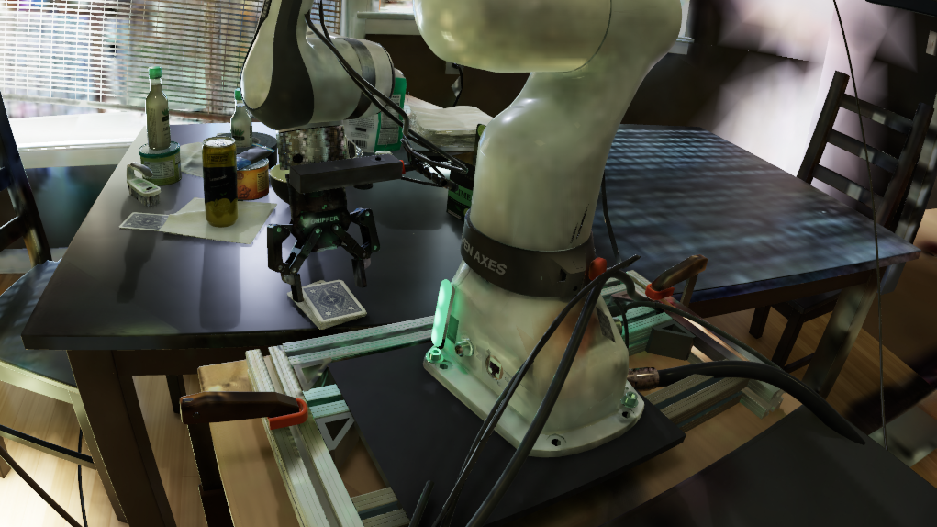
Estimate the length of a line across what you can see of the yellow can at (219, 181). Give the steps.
Real size: about 15.2 cm
Opposite edges: (218, 136), (221, 227)
Size in the image = sqrt((221 - 218)^2 + (227 - 136)^2) = 91 px
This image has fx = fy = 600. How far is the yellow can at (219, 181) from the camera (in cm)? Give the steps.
Depth = focal length * real size / size in the image = 600 * 15.2 / 91 = 100.2 cm
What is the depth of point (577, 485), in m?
0.415
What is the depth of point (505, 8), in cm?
36.9
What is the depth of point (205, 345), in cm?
70.6
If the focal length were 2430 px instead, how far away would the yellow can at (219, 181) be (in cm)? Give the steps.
Depth = focal length * real size / size in the image = 2430 * 15.2 / 91 = 405.9 cm
